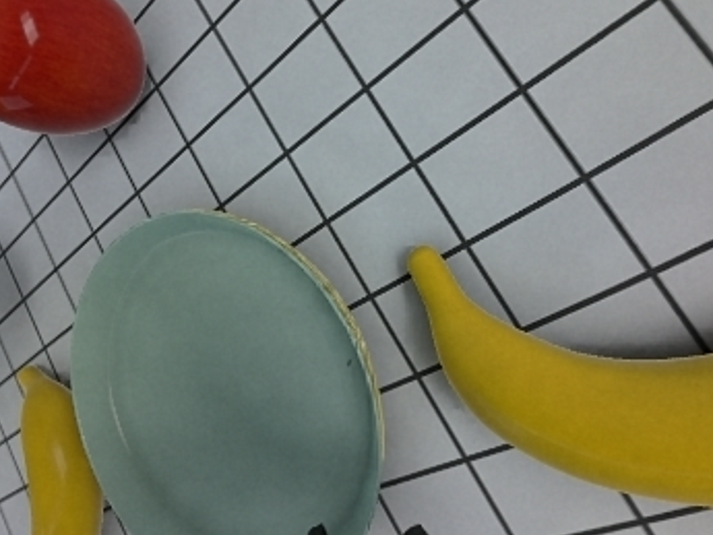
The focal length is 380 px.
Straight-line distance, the light green plate at <195, 424> to the surface at <273, 182>? No need to be exact.
=> Approximately 14cm.
quick q: the surface at <513, 38> farther from cam than the light green plate at <195, 424>? Write 1 for yes and 0 for no.
=> 0
closer one? the surface at <67, 438> / the surface at <197, 96>
=> The surface at <197, 96> is nearer the lens.
Is the surface at <34, 525> less than 40cm from the camera? Write 1 for yes and 0 for no.
=> 1
Find which of the surface at <91, 438> and the surface at <443, 500> lies farther from the camera.
=> The surface at <91, 438>.
